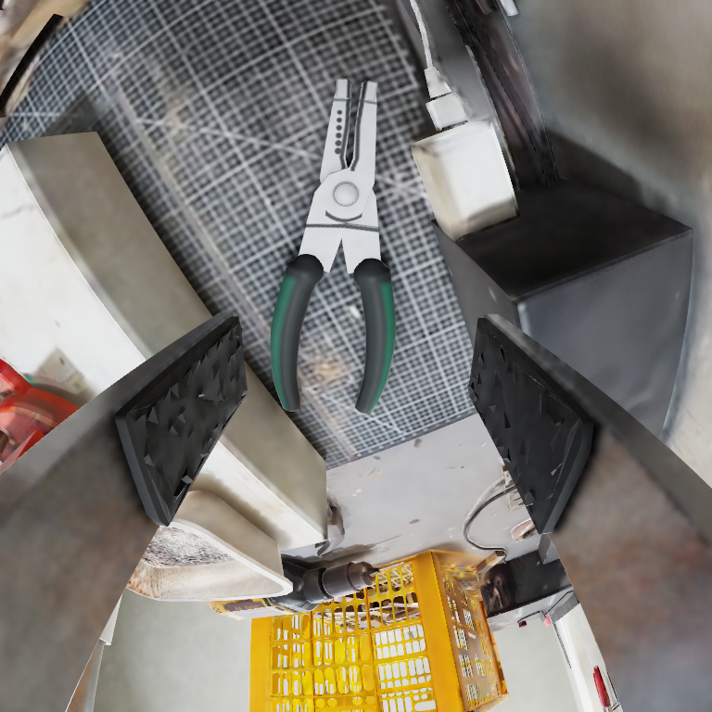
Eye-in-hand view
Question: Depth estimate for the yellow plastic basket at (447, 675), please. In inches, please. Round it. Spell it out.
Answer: eleven inches

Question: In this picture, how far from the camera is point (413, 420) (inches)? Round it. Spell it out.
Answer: eleven inches

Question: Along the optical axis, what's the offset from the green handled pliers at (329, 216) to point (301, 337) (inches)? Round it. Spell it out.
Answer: two inches

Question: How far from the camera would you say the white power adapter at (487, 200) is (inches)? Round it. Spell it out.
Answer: five inches

